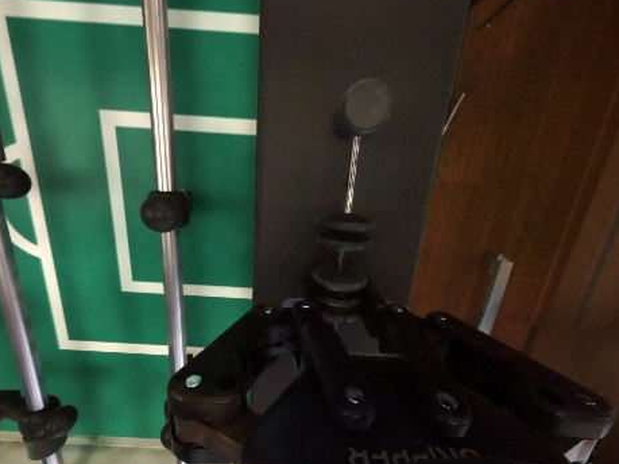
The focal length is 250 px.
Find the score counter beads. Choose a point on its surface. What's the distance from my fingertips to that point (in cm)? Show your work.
Where the fingertips would meet: at (334, 289), depth ≈ 17.1 cm
Score counter beads: at (332, 296), depth ≈ 14.6 cm
Forward = object depth - fingertip depth = 14.6 - 17.1 = -2.5 cm
Right of the fingertips ≈ -0.5 cm
Down from the fingertips ≈ -0.1 cm
Straight-line distance = √(forward² + right² + down²) = √((-2.5)² + (-0.5)² + (-0.1)²) = 2.6 cm
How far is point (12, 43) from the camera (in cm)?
24.0
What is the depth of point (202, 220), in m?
0.28
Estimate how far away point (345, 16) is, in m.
0.14
